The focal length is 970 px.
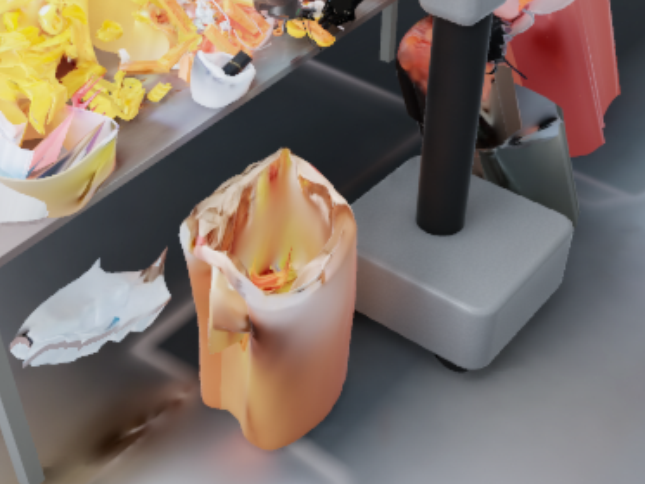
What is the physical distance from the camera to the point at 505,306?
2.297 meters

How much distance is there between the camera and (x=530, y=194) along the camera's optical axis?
107.26 inches

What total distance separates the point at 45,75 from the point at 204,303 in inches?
22.88

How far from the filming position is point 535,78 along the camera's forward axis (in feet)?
9.363

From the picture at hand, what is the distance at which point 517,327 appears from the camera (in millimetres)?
2452

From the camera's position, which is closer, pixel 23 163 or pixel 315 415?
pixel 23 163

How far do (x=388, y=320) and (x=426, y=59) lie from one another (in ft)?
2.320

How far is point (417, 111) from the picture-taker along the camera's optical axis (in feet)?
8.955

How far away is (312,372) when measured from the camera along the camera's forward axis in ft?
7.075

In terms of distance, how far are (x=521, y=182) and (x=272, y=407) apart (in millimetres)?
1011

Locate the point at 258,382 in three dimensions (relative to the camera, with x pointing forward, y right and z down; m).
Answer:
(2.117, -0.140, 0.309)

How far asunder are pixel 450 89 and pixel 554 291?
2.329 feet

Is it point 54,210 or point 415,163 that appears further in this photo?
point 415,163

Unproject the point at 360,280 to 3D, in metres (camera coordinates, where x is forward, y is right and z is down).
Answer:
(2.457, 0.097, 0.099)

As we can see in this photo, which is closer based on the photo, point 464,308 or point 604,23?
point 464,308

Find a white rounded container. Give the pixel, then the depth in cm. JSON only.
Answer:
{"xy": [213, 90], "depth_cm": 204.8}

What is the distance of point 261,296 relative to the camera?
6.363 feet

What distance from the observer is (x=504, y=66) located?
2.533m
